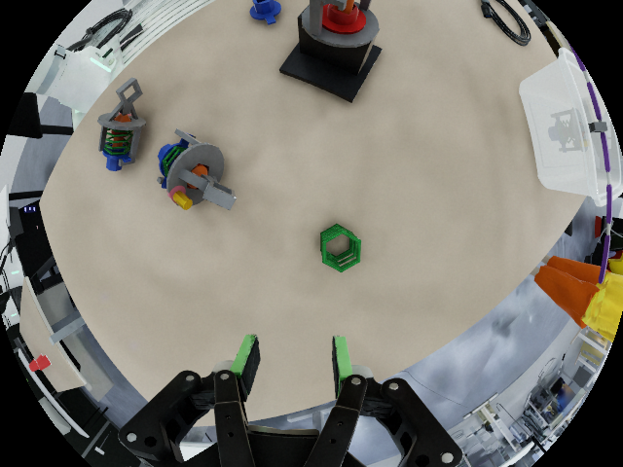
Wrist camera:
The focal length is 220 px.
Tell me how far it is between pixel <475, 314> and pixel <212, 273>. Give it in metres. A rough figure will do. Leave out the unit. 0.35
Tell me how far it is between the blue flanged collar at pixel <113, 163> and the red flanged disc at pixel <352, 23>. Give it in metres. A rough figure will do. Leave out the unit. 0.29
Tell me how far it is between the spring at pixel <357, 251> and pixel <352, 17>. Give it in metres. A rough figure will do. Leave out the unit. 0.19
Tell me how far it is between pixel <192, 275> and pixel <166, 52>. Give it in metres. A rough figure will do. Leave out the unit. 0.30
Tell me how far it is between pixel <326, 79> and pixel <461, 81>. Give it in metres. A rough figure will do. Leave out the unit. 0.18
What's the distance from my viewpoint to the red flanged disc at pixel <352, 23>? Give it in metres. A rough figure will do. Leave out the unit. 0.12
Camera-to-blue flanged collar at pixel <113, 163> range? Give it in metres. A rough figure will do. Leave out the unit. 0.18
